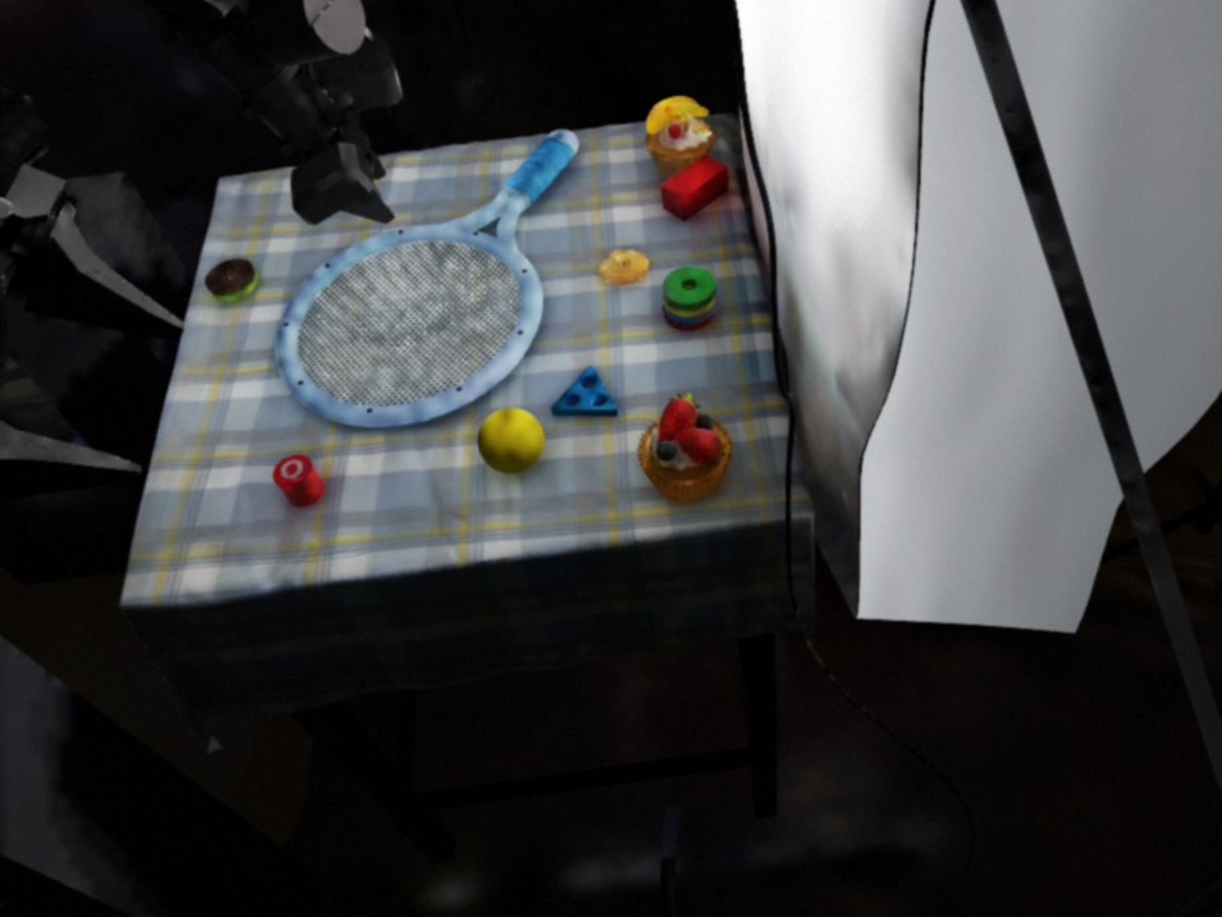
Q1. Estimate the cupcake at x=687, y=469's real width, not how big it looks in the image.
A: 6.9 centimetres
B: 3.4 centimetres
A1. A

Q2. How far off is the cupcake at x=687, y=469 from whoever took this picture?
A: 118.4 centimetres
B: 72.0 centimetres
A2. B

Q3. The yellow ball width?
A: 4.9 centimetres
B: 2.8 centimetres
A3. A

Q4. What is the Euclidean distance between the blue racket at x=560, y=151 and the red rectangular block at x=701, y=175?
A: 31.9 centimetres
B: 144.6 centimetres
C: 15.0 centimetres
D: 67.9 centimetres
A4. C

